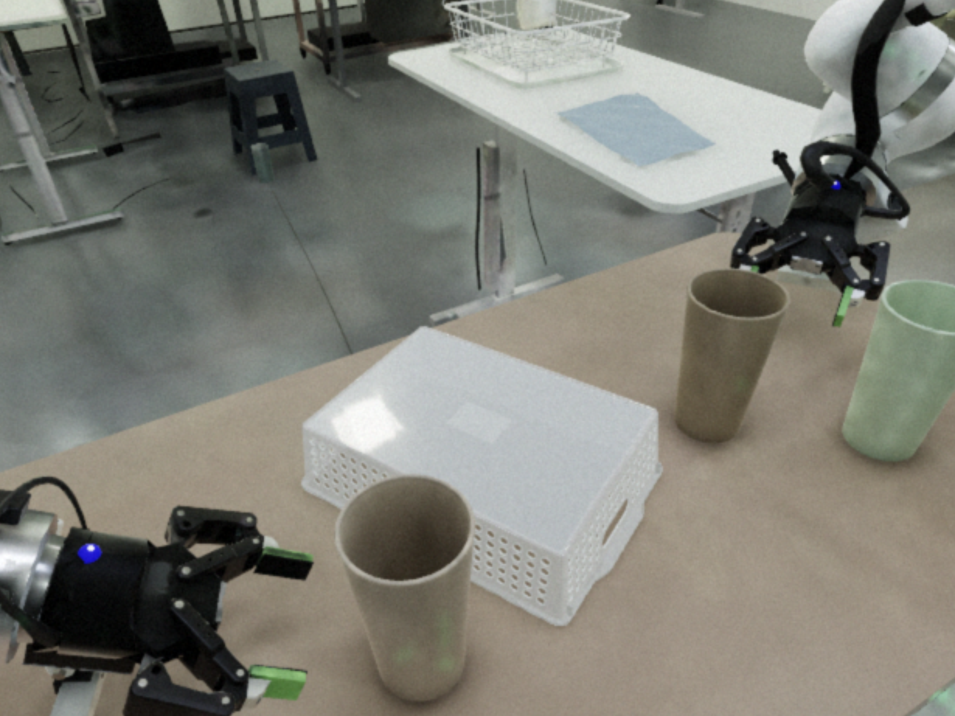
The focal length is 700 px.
The estimated length of the brown cup near (715,345) is 171 millimetres.
To fit around the brown cup near (715,345), the fingers should spread 77 millimetres.
Along the camera's viewing axis, the light green cup near (904,371) is 616 millimetres out.
